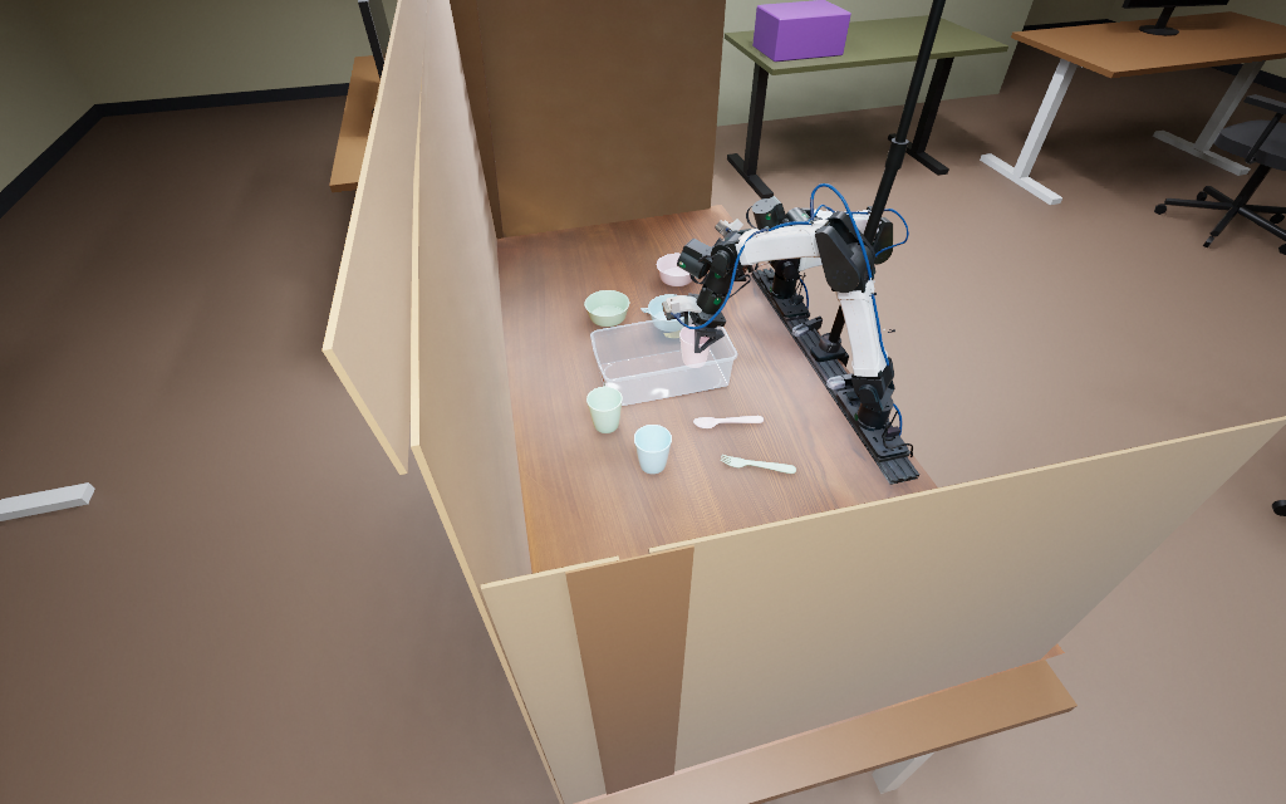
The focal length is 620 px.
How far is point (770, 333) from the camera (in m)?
1.619
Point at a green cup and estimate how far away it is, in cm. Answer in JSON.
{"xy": [602, 405], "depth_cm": 138.6}
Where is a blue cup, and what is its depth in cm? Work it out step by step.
Position in the image: (652, 460)
Endpoints: (653, 424), (653, 473)
Size in the image = 473 - 424 = 49 px
Physical size ~ 10.1 cm
Depth = focal length * physical size / size in the image = 620 * 10.1 / 49 = 127.8 cm
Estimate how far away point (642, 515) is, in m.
1.216
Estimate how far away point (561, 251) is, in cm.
191.5
